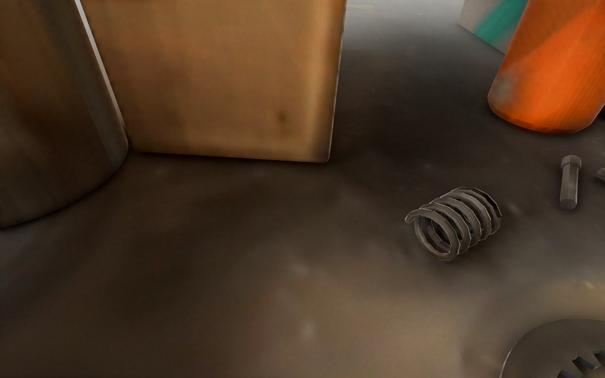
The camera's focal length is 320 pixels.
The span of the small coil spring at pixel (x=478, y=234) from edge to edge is 0.021 m.
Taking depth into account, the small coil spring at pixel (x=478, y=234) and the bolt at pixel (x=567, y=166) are 0.092 m apart.
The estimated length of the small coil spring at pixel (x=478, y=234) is 0.030 m.
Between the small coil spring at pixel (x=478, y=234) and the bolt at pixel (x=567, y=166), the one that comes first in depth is the small coil spring.
